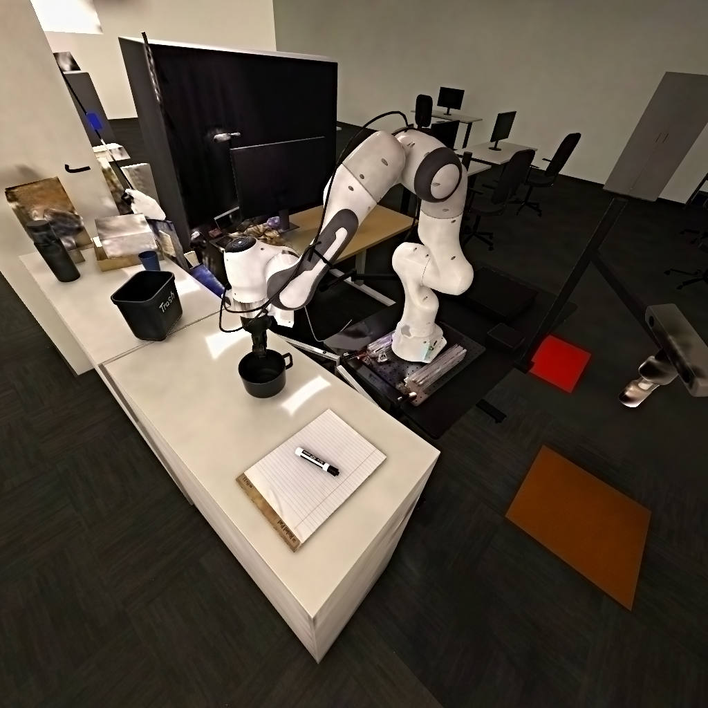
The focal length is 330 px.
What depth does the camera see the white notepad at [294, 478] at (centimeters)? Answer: 77.8 centimeters.
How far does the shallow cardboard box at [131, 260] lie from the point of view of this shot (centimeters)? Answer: 141.0 centimeters.
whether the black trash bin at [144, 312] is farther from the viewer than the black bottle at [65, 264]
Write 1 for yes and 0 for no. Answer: 0
